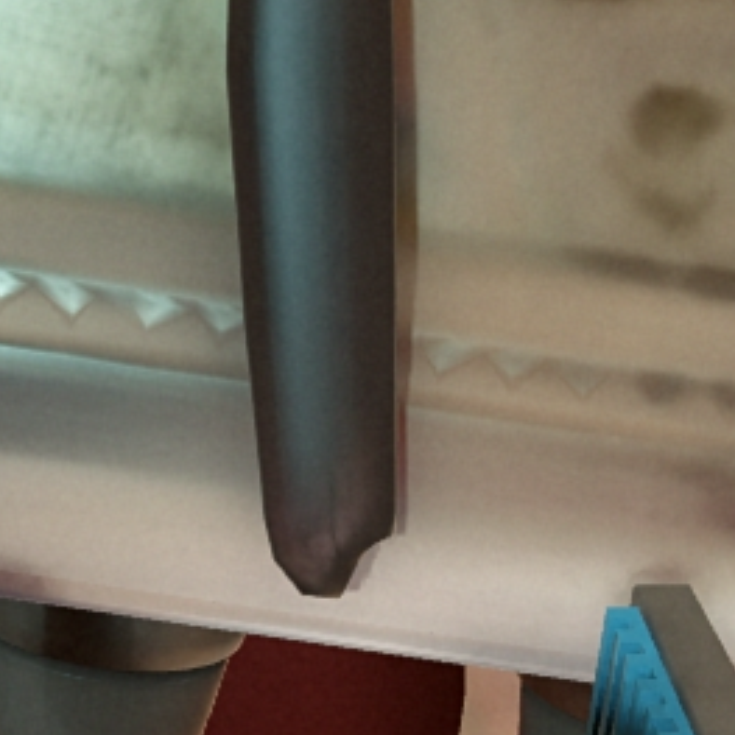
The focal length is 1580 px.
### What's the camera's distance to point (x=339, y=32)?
18.4 cm

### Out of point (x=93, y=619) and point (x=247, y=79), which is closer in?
point (x=247, y=79)

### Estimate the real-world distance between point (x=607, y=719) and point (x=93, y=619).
9.7 cm

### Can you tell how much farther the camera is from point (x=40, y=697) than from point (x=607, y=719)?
7.9 cm

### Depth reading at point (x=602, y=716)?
16.5 cm

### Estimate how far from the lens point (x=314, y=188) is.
18.6 cm

